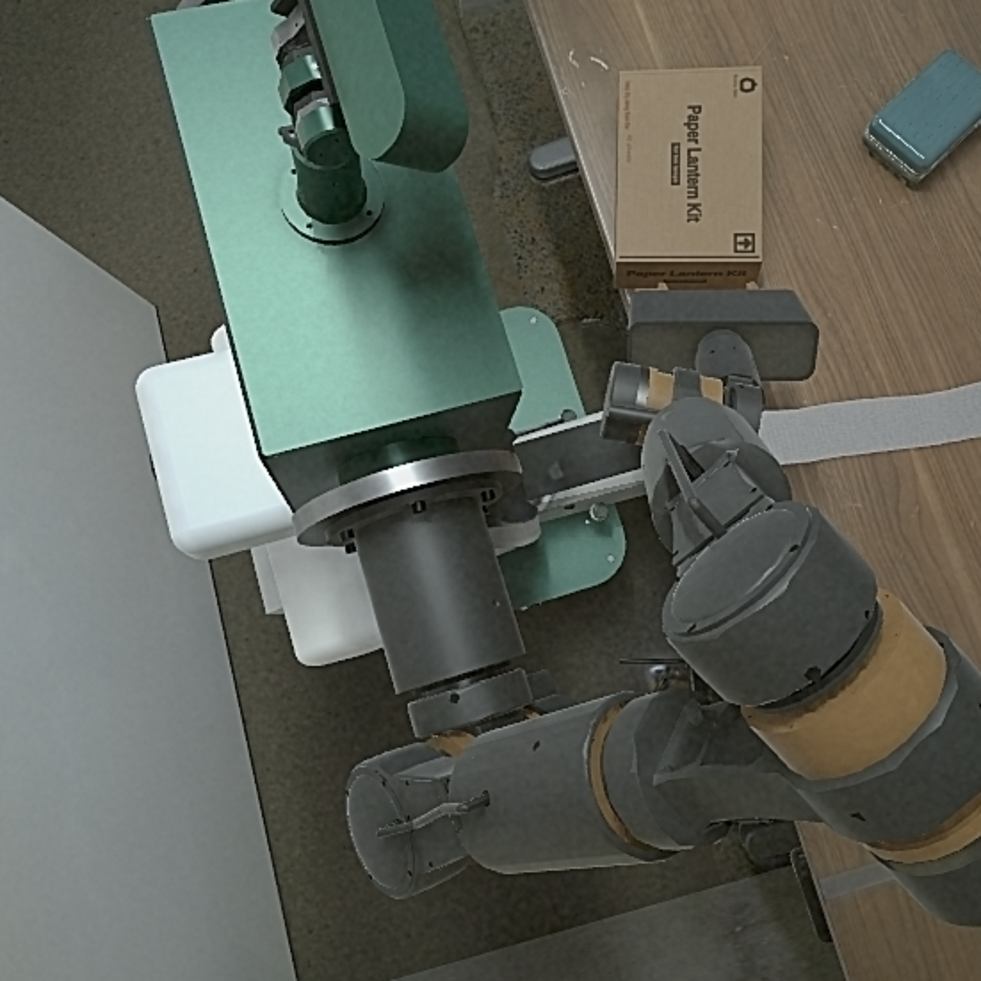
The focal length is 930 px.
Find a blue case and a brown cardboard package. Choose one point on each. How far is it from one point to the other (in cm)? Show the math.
Blue case: pixel (939, 98), depth: about 91.3 cm
Brown cardboard package: pixel (689, 141), depth: about 90.6 cm
Difference in the image plane: about 25.0 cm
Depth difference = 91.3 - 90.6 = 0.7 cm
Distance = sqrt(difference in the image plane^2 + depth difference^2) = sqrt(25.0^2 + 0.7^2) = 25.0 cm
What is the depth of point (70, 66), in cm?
204.1
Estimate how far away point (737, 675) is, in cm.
28.9
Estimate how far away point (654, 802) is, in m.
0.373
